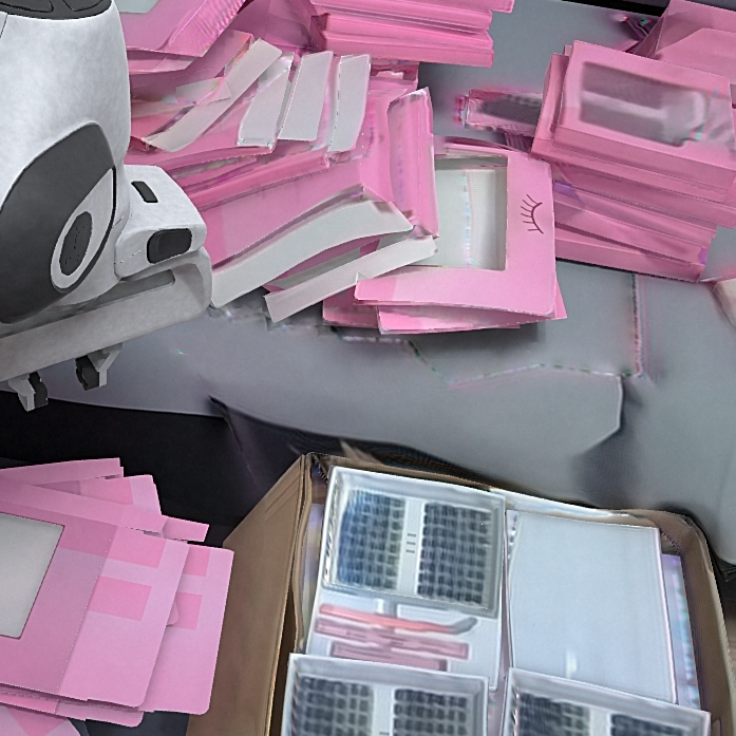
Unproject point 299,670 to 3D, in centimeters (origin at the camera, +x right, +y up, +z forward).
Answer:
(-5.3, -23.2, 87.0)

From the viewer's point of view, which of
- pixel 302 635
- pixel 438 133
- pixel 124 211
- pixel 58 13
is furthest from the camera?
pixel 438 133

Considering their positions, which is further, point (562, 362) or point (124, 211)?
point (562, 362)

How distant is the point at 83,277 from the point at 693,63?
0.84 meters

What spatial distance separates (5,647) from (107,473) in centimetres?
19.2

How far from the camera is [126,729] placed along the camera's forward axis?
1.17m

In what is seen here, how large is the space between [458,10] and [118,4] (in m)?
0.32

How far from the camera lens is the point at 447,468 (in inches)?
40.22

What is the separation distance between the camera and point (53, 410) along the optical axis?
1012mm

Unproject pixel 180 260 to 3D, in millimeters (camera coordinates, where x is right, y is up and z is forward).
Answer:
(-116, 66, 693)

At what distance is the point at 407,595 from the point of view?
37.40 inches

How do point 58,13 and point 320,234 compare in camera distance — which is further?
point 320,234

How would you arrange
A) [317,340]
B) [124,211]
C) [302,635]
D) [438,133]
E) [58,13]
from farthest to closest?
[438,133]
[317,340]
[302,635]
[124,211]
[58,13]

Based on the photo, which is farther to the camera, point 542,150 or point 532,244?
point 542,150

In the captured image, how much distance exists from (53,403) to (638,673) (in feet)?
1.81

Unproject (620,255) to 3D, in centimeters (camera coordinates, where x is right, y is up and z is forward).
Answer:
(23.7, 10.6, 107.0)

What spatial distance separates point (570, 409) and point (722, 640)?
228mm

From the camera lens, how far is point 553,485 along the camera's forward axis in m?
1.04

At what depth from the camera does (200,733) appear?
3.104ft

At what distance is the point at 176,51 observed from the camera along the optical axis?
88.7 cm

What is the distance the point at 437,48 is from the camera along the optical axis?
3.583 feet

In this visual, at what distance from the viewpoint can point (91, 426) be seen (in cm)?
102.6

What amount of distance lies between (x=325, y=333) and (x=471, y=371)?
0.13 metres
